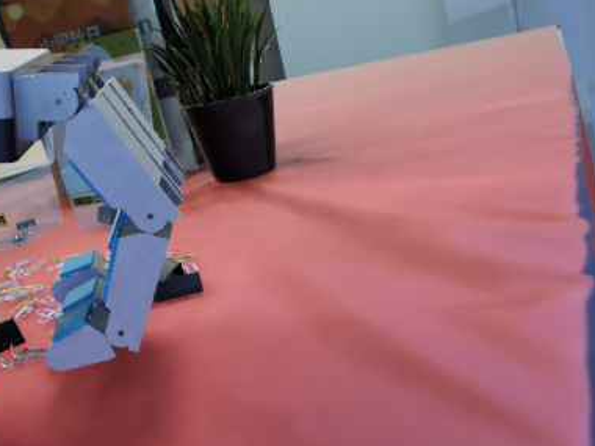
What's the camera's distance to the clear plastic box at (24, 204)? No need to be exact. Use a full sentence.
The distance between the lens and the clear plastic box at (24, 204) is 0.68 metres.
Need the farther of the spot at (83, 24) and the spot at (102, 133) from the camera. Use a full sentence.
Checking the spot at (83, 24) against the spot at (102, 133), the farther from the camera turns out to be the spot at (83, 24).
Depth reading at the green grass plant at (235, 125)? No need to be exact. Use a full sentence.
The distance between the lens and the green grass plant at (235, 125) is 0.72 metres.
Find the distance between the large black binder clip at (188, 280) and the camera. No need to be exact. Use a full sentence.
From where the picture was taken, the large black binder clip at (188, 280) is about 0.46 metres away.
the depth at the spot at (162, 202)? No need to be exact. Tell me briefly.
The spot at (162, 202) sits 0.33 metres from the camera.
